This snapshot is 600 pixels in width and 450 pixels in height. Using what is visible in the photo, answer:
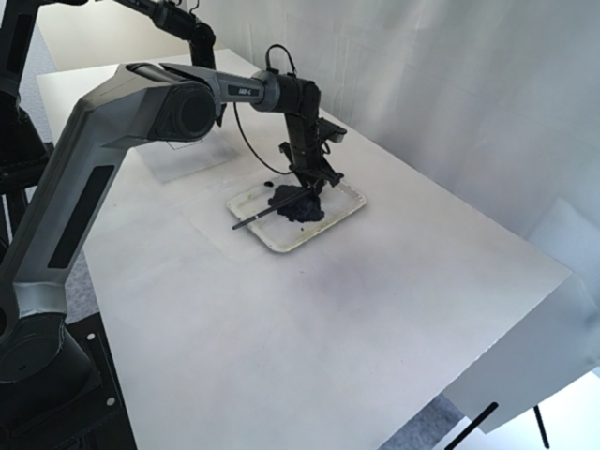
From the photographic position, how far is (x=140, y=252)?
60.0cm

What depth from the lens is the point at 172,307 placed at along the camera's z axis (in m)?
0.521

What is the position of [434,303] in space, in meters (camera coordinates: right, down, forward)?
(0.227, 0.132, 0.551)

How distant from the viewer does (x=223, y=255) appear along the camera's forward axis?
1.983 ft

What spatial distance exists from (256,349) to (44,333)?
25.8 cm

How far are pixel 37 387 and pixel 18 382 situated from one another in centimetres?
2.2

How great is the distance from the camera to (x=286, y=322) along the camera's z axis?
512 millimetres

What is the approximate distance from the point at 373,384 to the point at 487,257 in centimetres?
35.5

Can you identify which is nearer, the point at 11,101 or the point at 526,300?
the point at 526,300

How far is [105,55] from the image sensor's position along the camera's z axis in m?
1.345

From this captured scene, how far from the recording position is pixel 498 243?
661 millimetres

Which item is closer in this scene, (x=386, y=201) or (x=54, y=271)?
(x=54, y=271)

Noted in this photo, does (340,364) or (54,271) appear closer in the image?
(54,271)

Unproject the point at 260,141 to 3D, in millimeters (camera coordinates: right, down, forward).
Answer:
(-111, -233, 908)

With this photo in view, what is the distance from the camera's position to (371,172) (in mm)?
821

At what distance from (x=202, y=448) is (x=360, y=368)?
8.82 inches

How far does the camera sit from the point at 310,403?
429mm
